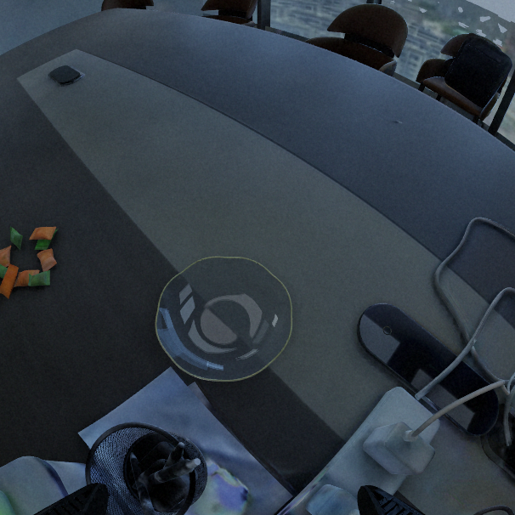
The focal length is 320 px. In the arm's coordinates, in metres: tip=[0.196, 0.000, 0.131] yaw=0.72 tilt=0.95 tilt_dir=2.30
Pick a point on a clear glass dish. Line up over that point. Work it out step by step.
Clear glass dish: at (239, 321)
Going straight down, the gripper lands at: (241, 454)
Error right in the picture ≈ -0.002 m
Error up in the picture ≈ 0.151 m
Picture right, in the arm's axes = (cos(yaw), sin(yaw)) = (cos(0.72), sin(0.72)) = (0.752, 0.659)
Picture up, in the arm's axes = (-sin(yaw), cos(yaw)) = (-0.659, 0.752)
Move = error right * picture right + error up * picture up = -0.002 * (0.752, 0.659) + 0.151 * (-0.659, 0.752) = (-0.101, 0.112) m
New position = tip + move = (0.196, 0.000) + (-0.101, 0.112) = (0.095, 0.112) m
Length of the move = sqrt((-0.101)^2 + 0.112^2) = 0.151 m
Already lined up (within 0.02 m)? 0.151 >= 0.02, so no
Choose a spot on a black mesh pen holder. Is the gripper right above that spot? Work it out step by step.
Black mesh pen holder: at (184, 493)
Going straight down, the gripper lands at: (241, 454)
Error right in the picture ≈ -0.046 m
Error up in the picture ≈ -0.036 m
Picture right, in the arm's axes = (cos(yaw), sin(yaw)) = (cos(0.72), sin(0.72)) = (0.752, 0.659)
Picture up, in the arm's axes = (-sin(yaw), cos(yaw)) = (-0.659, 0.752)
Move = error right * picture right + error up * picture up = -0.046 * (0.752, 0.659) + (-0.036) * (-0.659, 0.752) = (-0.011, -0.057) m
New position = tip + move = (0.196, 0.000) + (-0.011, -0.057) = (0.185, -0.057) m
Length of the move = sqrt((-0.011)^2 + (-0.057)^2) = 0.058 m
Lined up (within 0.02 m)? 0.058 >= 0.02, so no
